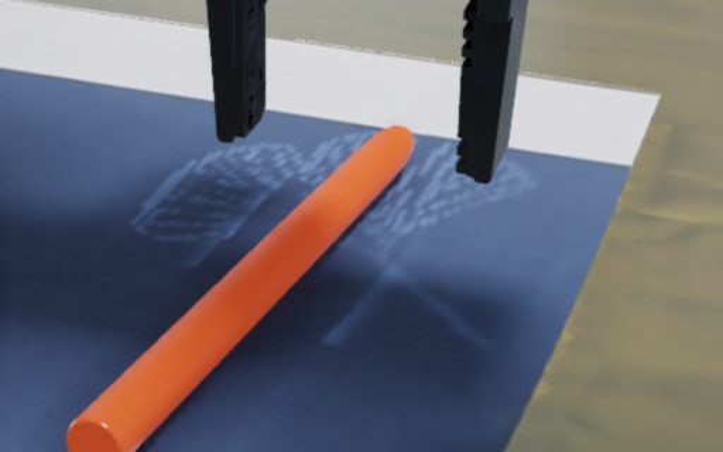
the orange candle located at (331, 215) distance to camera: 500 mm.
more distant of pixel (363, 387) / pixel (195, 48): Pixel (195, 48).
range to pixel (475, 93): 458 mm.
